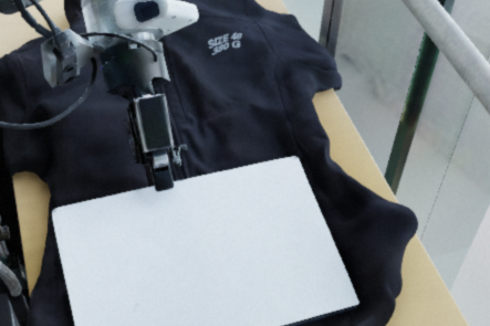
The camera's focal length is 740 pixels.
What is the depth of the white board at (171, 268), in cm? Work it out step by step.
Real span ≈ 29.9 cm
Edges: (68, 297), (327, 225)
Span in the image = √((327 - 68)² + (297 - 225)²) = 269 px
Depth = focal length · real span / span in the image = 740 · 29.9 / 269 = 82.3 cm
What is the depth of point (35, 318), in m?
0.774
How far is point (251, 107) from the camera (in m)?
0.996
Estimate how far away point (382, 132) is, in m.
1.366
